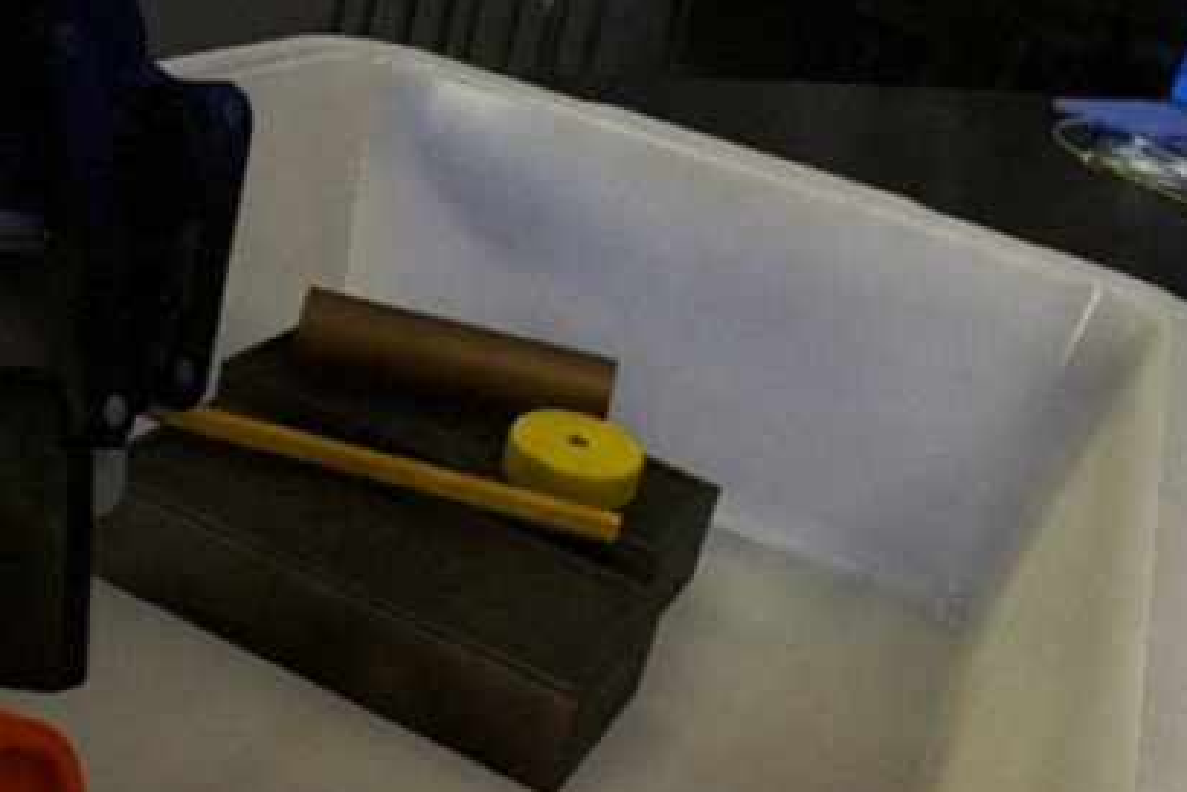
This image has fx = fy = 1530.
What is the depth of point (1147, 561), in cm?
24.2
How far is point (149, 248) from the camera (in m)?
0.264
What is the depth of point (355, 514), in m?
0.345
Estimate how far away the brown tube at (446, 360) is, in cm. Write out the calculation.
Physical size ≈ 8.2 cm
Opposite edges: (298, 325), (611, 399)
Size in the image = √((611 − 298)² + (399 − 325)²) = 322 px
Depth = focal length × physical size / size in the image = 1530 × 8.2 / 322 = 39.0 cm
